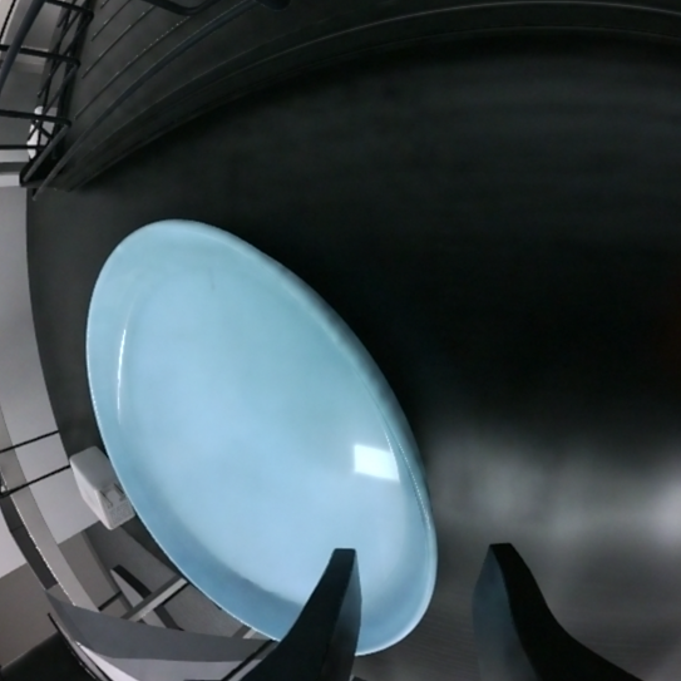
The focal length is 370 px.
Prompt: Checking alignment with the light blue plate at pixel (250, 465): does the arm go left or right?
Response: left

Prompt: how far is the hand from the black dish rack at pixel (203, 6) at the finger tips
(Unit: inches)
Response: 5.9 inches

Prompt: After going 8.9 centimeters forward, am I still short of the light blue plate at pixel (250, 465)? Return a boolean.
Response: false

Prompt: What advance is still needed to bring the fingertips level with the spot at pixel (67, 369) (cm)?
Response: 14.9 centimeters

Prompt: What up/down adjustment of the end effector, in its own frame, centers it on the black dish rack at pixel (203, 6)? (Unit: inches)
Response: up by 5.6 inches

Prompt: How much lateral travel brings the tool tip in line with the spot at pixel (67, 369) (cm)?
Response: left by 26.4 centimeters

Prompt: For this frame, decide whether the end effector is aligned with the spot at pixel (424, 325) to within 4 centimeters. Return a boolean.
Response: false

